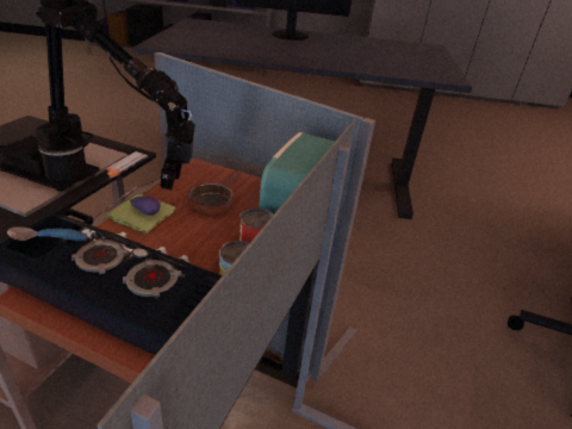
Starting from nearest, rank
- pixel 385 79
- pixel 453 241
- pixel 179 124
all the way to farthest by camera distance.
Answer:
1. pixel 179 124
2. pixel 385 79
3. pixel 453 241

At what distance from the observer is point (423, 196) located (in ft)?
8.282

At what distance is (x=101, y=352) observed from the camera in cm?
62.9

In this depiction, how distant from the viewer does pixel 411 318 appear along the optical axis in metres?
1.725

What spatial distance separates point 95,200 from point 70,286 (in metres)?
1.664

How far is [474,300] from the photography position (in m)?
1.843

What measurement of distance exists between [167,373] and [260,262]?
0.214 meters

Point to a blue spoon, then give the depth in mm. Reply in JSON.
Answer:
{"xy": [19, 231], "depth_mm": 758}

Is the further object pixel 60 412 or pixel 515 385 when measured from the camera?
pixel 515 385

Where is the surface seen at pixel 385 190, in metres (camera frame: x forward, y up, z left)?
(2.543, 0.142, -0.575)

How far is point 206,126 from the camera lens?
1249mm

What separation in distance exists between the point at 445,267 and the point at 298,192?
152.7 centimetres

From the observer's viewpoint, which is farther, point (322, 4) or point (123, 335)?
point (322, 4)

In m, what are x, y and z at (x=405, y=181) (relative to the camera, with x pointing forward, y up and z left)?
(2.511, 0.187, -0.682)

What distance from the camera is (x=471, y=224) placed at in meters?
2.321

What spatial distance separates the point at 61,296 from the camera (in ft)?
2.167

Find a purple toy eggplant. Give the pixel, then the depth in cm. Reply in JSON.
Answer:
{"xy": [142, 203], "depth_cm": 88.5}

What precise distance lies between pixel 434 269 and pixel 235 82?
1.319 m

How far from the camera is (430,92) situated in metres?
2.219
